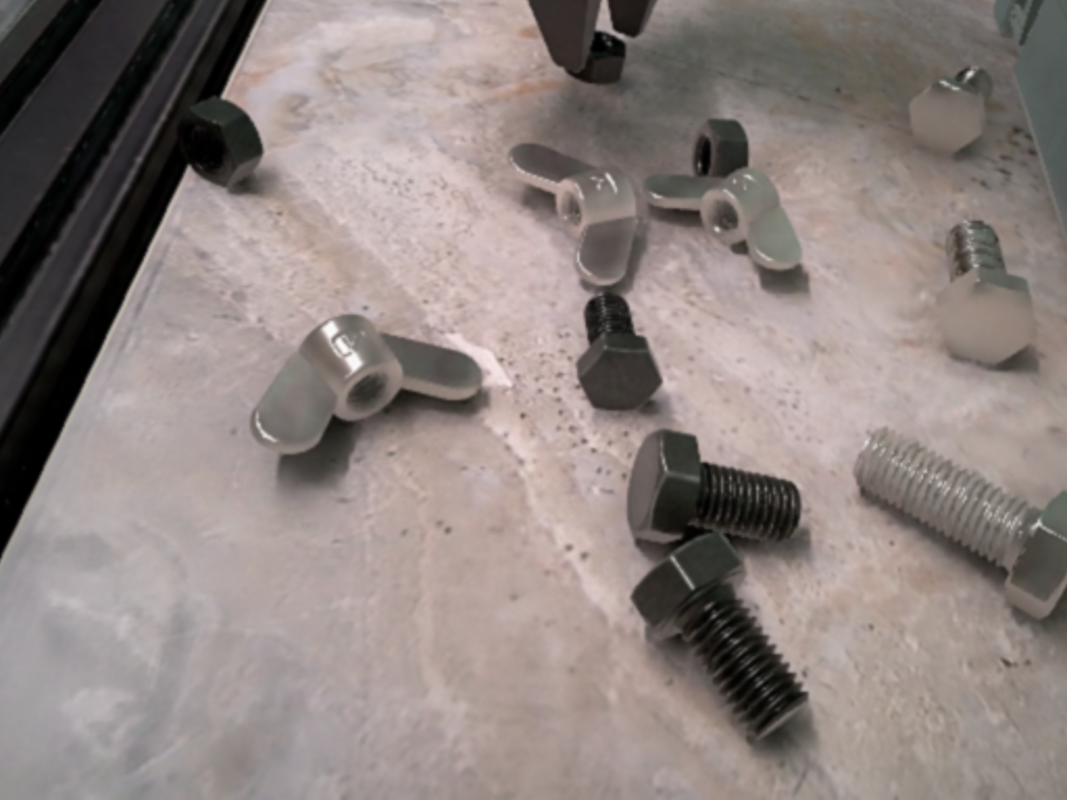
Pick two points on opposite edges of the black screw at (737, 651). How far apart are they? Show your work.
Actual size ≈ 3.5 cm
Edge pixels: (668, 556), (787, 720)
Size in pixels = √((787 − 668)² + (720 − 556)²) = 203 px
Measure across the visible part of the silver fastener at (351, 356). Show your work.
Actual size ≈ 2.3 cm
Edge pixels: (338, 316), (370, 414)
Size in pixels = √((370 − 338)² + (414 − 316)²) = 103 px
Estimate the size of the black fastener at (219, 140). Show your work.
Actual size ≈ 2.3 cm
Edge pixels: (200, 102), (239, 181)
Size in pixels = √((239 − 200)² + (181 − 102)²) = 88 px
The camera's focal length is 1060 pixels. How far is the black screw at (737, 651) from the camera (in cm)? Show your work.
Depth = focal length × actual size / size in pixels = 1060 × 3.5 / 203 = 18.3 cm
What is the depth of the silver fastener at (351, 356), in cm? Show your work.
Depth = focal length × actual size / size in pixels = 1060 × 2.3 / 103 = 23.7 cm
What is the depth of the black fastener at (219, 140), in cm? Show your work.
Depth = focal length × actual size / size in pixels = 1060 × 2.3 / 88 = 27.7 cm
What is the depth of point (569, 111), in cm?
36.0
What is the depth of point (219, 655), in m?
0.189
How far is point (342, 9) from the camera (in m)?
0.390
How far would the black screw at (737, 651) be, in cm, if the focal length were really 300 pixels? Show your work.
Depth = focal length × actual size / size in pixels = 300 × 3.5 / 203 = 5.2 cm
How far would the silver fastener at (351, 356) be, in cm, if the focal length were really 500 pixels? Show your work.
Depth = focal length × actual size / size in pixels = 500 × 2.3 / 103 = 11.2 cm
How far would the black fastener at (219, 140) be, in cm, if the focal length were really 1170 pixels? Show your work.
Depth = focal length × actual size / size in pixels = 1170 × 2.3 / 88 = 30.6 cm
